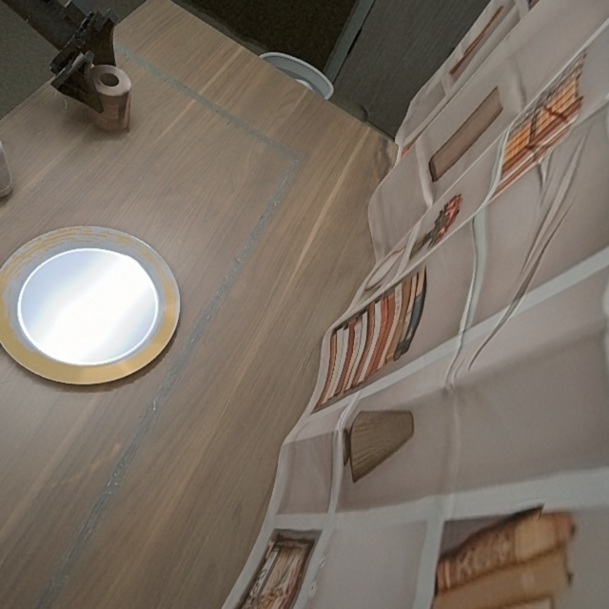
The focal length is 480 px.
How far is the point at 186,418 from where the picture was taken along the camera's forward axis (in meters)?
0.72

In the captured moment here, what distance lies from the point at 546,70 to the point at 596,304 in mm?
455

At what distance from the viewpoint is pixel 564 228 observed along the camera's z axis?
0.37 m

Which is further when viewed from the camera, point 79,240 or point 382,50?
point 382,50

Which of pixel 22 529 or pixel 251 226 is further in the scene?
pixel 251 226

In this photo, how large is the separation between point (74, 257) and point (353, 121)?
70.2 cm

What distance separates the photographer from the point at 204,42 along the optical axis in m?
1.06

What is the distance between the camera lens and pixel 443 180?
78.3 centimetres

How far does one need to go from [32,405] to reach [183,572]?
302mm

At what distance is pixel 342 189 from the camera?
1.02 metres

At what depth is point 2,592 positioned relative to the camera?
1.844 feet

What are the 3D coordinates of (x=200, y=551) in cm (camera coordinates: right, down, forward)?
(-14.2, 33.5, 65.0)

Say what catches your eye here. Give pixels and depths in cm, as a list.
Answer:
- tan roll (118, 118): 85.8 cm
- white plate (81, 274): 74.8 cm

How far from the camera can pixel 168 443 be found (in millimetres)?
693

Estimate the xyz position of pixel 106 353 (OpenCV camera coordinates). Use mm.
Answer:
(-295, 73, 712)

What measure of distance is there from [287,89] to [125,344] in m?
0.70

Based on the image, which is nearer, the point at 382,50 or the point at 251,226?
the point at 251,226

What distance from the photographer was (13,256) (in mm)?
710
